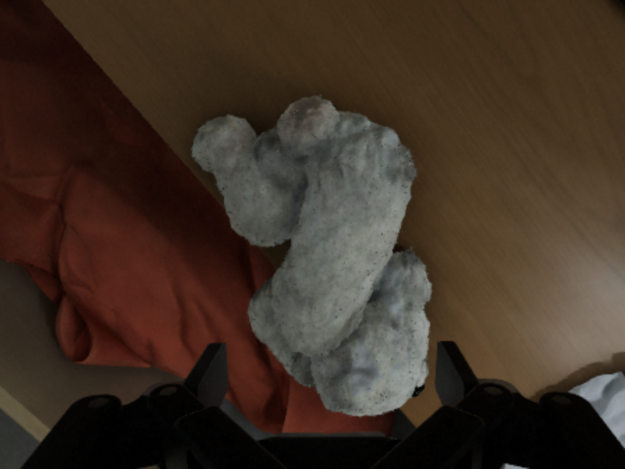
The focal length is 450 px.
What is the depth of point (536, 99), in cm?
26.6
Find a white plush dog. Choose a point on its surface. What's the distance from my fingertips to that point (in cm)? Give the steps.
Where the fingertips would meet: pixel (331, 351), depth ≈ 19.7 cm
White plush dog: pixel (361, 348), depth ≈ 24.5 cm
Forward = object depth − fingertip depth = 24.5 − 19.7 = 4.8 cm
Right of the fingertips ≈ 1.6 cm
Down from the fingertips ≈ 0.7 cm
Straight-line distance = √(forward² + right² + down²) = √(4.8² + 1.6² + 0.7²) = 5.1 cm
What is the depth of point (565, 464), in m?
0.130
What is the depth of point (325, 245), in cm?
22.0
